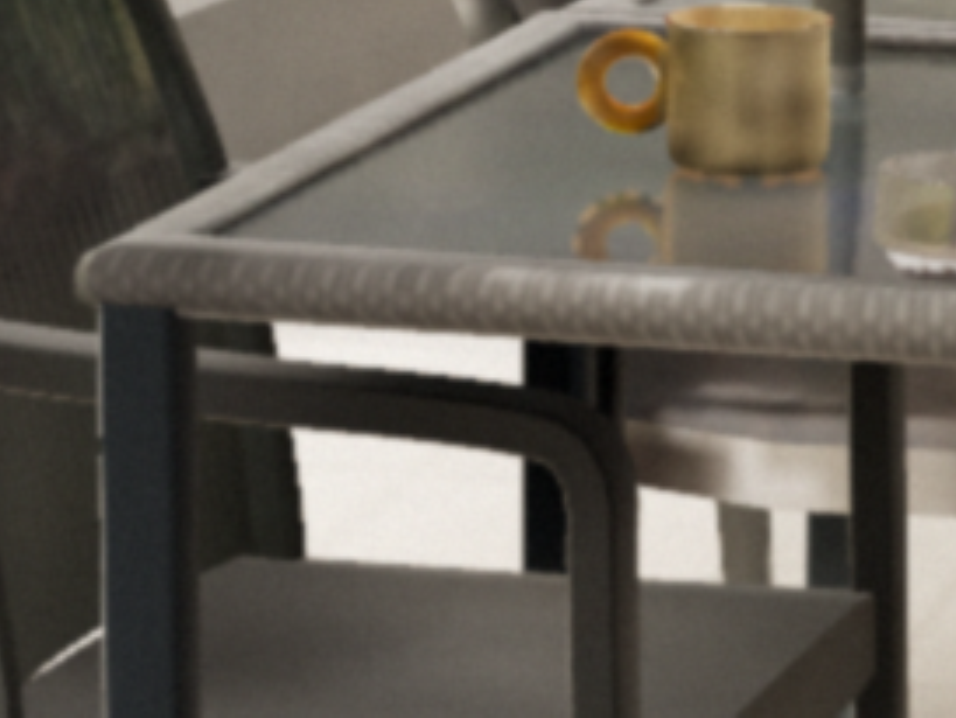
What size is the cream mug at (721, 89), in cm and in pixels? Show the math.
Real size ≈ 14.2 cm
Opposite edges: (578, 85), (829, 93)
Apparent size = √((829 − 578)² + (93 − 85)²) = 251 px
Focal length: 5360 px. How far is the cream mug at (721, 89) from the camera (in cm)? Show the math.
Distance = focal length × real size ÷ apparent size = 5360 × 14.2 ÷ 251 = 303.2 cm
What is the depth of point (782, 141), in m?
2.96
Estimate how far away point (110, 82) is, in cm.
334.3
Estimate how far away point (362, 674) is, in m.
3.17
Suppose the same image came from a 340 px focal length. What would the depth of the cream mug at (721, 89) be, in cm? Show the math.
Distance = focal length × real size ÷ apparent size = 340 × 14.2 ÷ 251 = 19.2 cm
